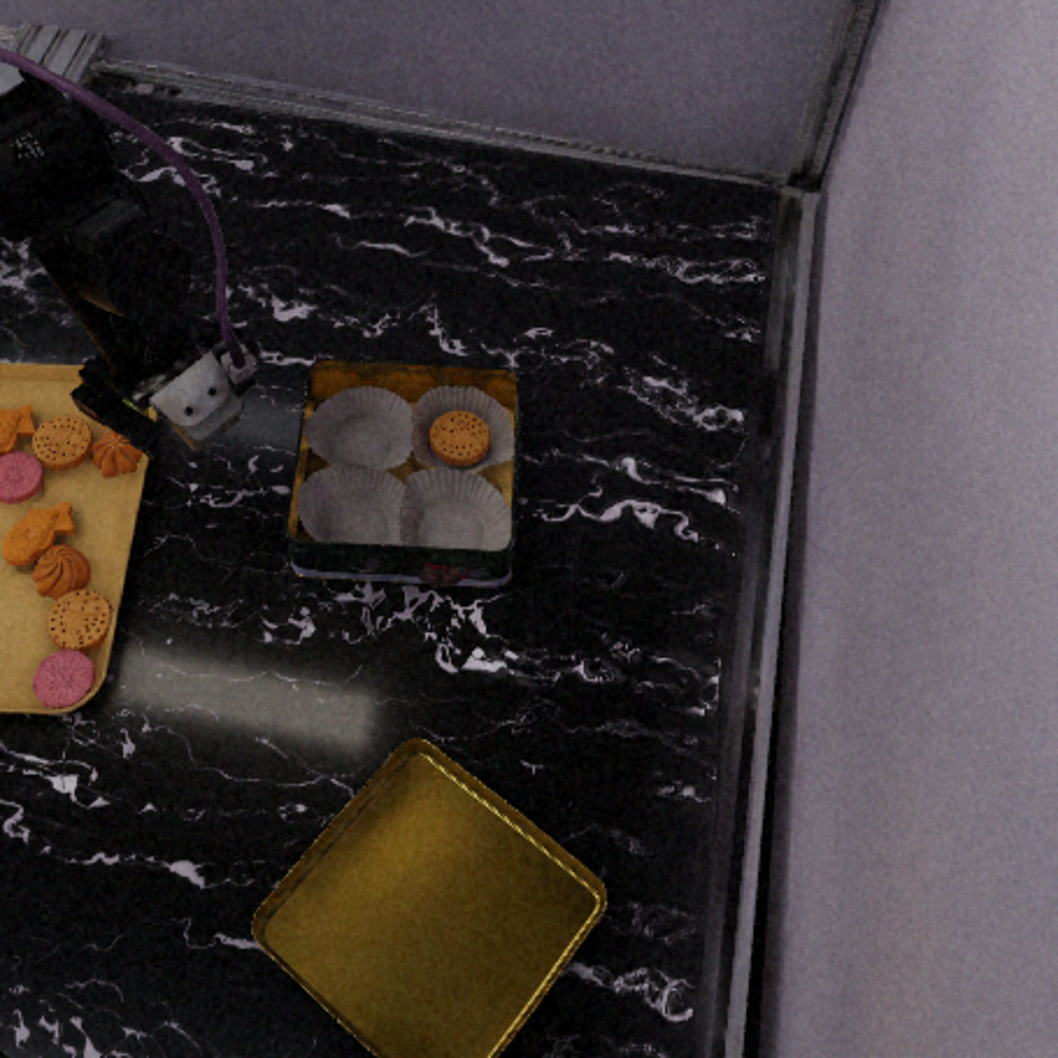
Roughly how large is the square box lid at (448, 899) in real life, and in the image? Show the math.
Physical size ~ 17.7 cm
Edge pixels: (342, 1027), (521, 813)
Size in pixels = sqrt((521 - 342)**2 + (1027 - 813)**2) = 279 px
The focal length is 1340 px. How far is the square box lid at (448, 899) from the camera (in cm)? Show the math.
Depth = focal length * physical size / size in pixels = 1340 * 17.7 / 279 = 85.0 cm
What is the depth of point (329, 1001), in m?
0.85
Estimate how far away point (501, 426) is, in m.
1.09
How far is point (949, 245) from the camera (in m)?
0.76
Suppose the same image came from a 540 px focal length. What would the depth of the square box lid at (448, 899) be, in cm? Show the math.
Depth = focal length * physical size / size in pixels = 540 * 17.7 / 279 = 34.3 cm
